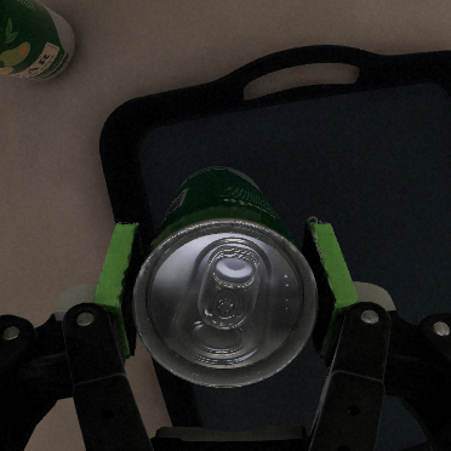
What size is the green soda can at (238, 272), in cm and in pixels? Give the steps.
Real size ≈ 6.0 cm
Opposite edges: (186, 380), (271, 206)
Size in the image = sqrt((271 - 186)^2 + (380 - 206)^2) = 194 px
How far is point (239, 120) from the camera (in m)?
0.30
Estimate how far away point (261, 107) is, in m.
0.29
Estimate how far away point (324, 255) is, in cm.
12.0
